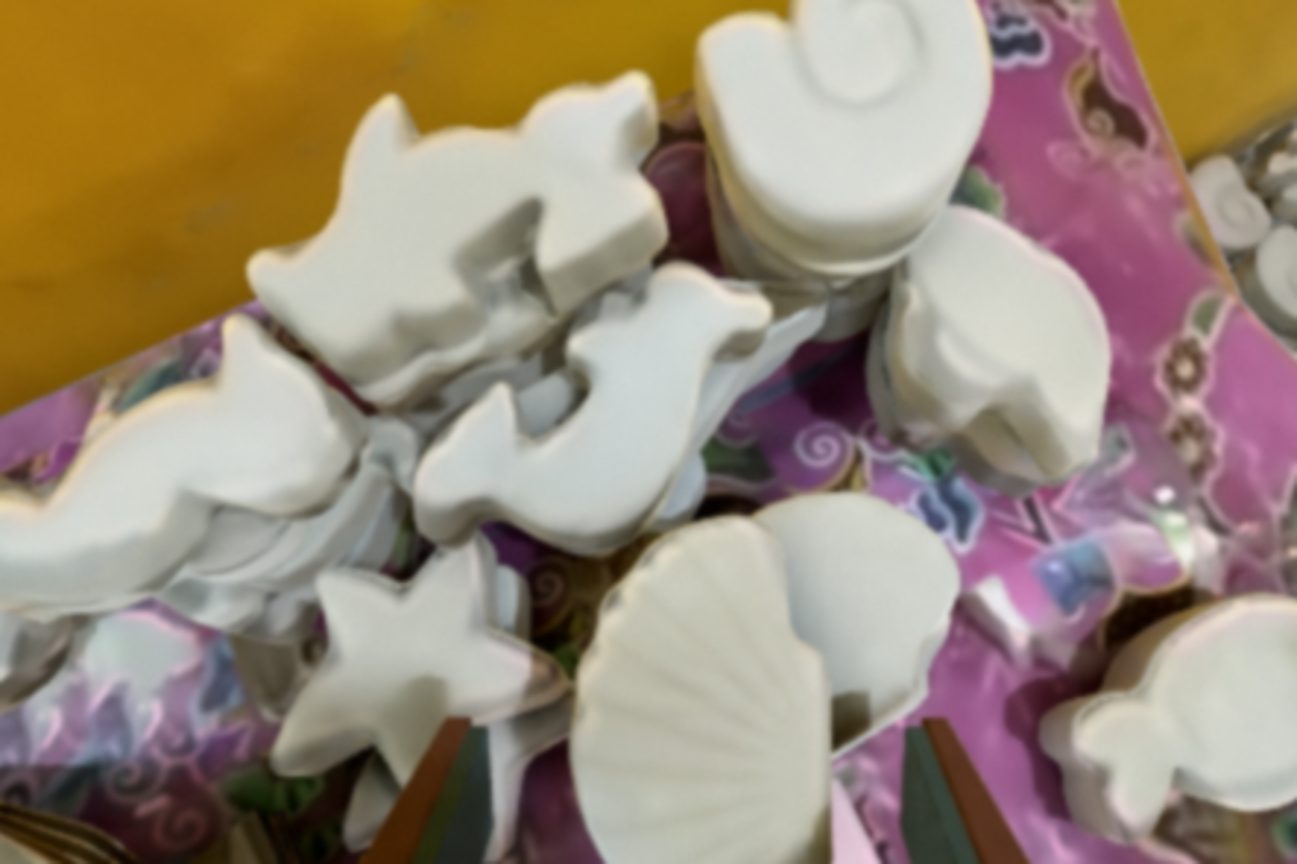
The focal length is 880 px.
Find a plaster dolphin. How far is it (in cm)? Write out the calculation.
Location: (569, 467)
Endpoints: (500, 521), (749, 290)
Size in pixels = √((749 - 500)² + (521 - 290)²) = 340 px
True size ≈ 7.6 cm
Distance = focal length · true size / size in pixels = 880 · 7.6 / 340 = 19.7 cm
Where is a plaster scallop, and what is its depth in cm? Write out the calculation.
Location: (721, 660)
Endpoints: (568, 735), (831, 730)
Size in pixels = √((831 - 568)² + (735 - 730)²) = 263 px
True size ≈ 4.5 cm
Distance = focal length · true size / size in pixels = 880 · 4.5 / 263 = 15.1 cm
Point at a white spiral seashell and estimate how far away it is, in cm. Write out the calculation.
Location: (838, 188)
Endpoints: (729, 193), (983, 23)
Size in pixels = √((983 - 729)² + (193 - 23)²) = 306 px
True size ≈ 7.3 cm
Distance = focal length · true size / size in pixels = 880 · 7.3 / 306 = 21.0 cm
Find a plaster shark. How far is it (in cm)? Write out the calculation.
Location: (581, 144)
Endpoints: (264, 307), (655, 117)
Size in pixels = √((655 - 264)² + (307 - 117)²) = 435 px
True size ≈ 9.5 cm
Distance = focal length · true size / size in pixels = 880 · 9.5 / 435 = 19.2 cm
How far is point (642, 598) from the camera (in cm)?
15.8
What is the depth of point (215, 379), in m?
0.18
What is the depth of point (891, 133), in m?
0.20
